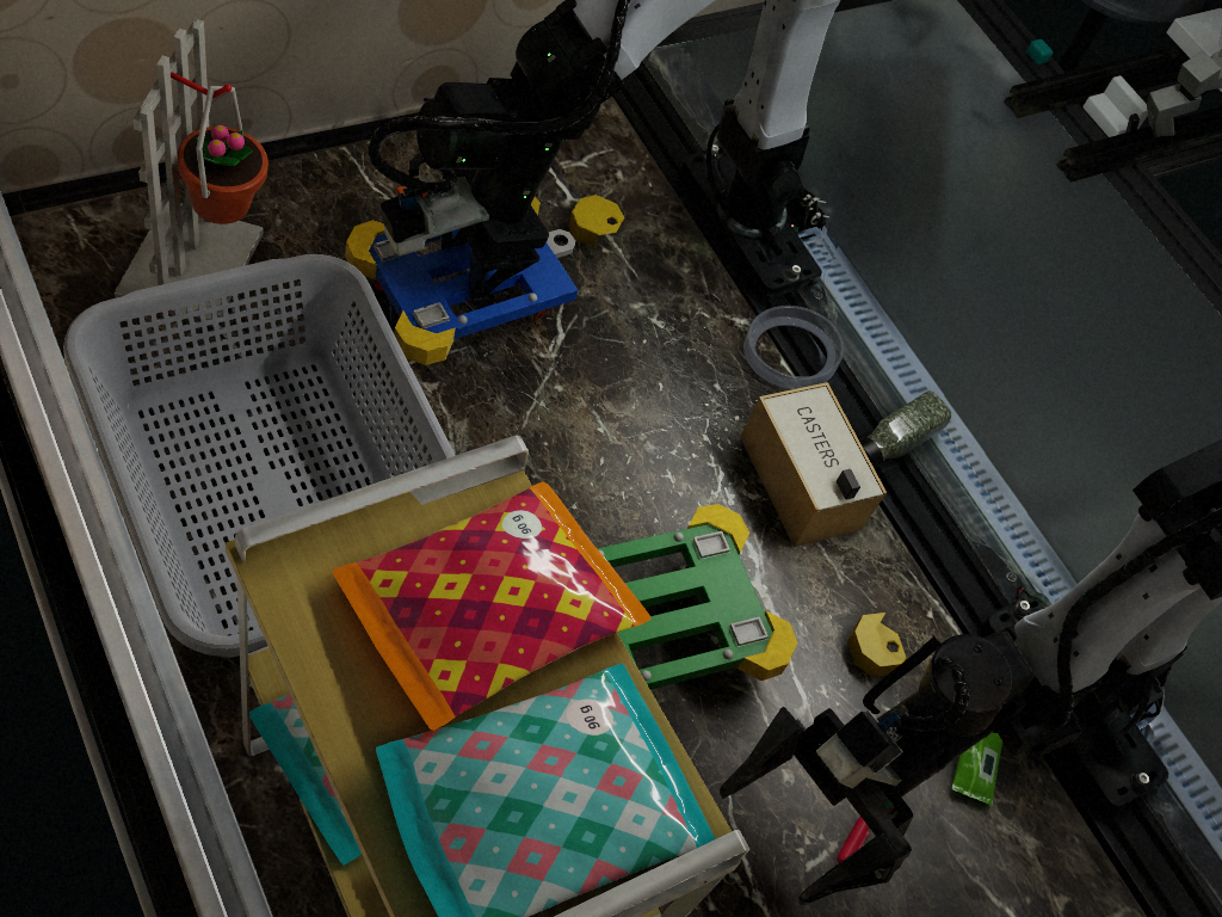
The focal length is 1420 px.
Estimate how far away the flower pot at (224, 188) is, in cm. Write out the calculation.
Actual span ≈ 7.7 cm
Edge pixels: (180, 174), (254, 138)
Span in pixels = √((254 - 180)² + (174 - 138)²) = 82 px
Distance = focal length × actual span / span in pixels = 1420 × 7.7 / 82 = 133.3 cm
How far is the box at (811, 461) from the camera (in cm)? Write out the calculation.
Actual span ≈ 15.1 cm
Edge pixels: (777, 392), (847, 533)
Span in pixels = √((847 - 777)² + (533 - 392)²) = 157 px
Distance = focal length × actual span / span in pixels = 1420 × 15.1 / 157 = 136.6 cm
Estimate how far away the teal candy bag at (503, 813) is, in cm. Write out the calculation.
Actual span ≈ 16.6 cm
Edge pixels: (405, 847), (674, 756)
Span in pixels = √((674 - 405)² + (847 - 756)²) = 284 px
Distance = focal length × actual span / span in pixels = 1420 × 16.6 / 284 = 83.0 cm
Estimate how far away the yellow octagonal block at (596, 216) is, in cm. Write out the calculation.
Actual span ≈ 5.5 cm
Edge pixels: (583, 243), (605, 199)
Span in pixels = √((605 - 583)² + (243 - 199)²) = 49 px
Distance = focal length × actual span / span in pixels = 1420 × 5.5 / 49 = 159.4 cm
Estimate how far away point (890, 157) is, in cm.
168.0
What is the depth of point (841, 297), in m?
1.540
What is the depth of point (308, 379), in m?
1.345
